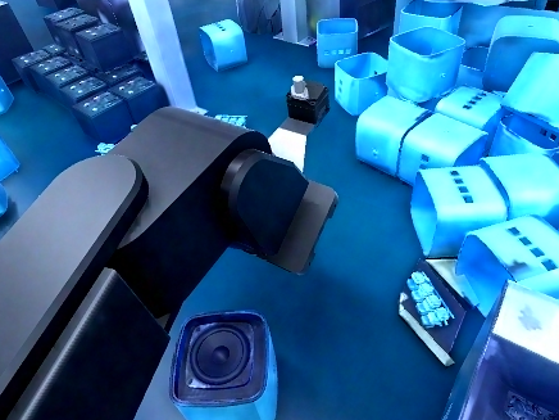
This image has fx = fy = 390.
the screw feeder located at (519, 330) depth value: 21 cm.
distance from camera to the spot at (110, 211): 15 cm.
far object the empty blue shell located at (453, 190) vs the spot at (57, 99): The spot at (57, 99).
distance camera to the spot at (449, 365): 34 cm.
depth at the spot at (421, 156): 45 cm.
distance camera to the spot at (67, 242): 15 cm.
the spot at (90, 280) depth value: 14 cm.
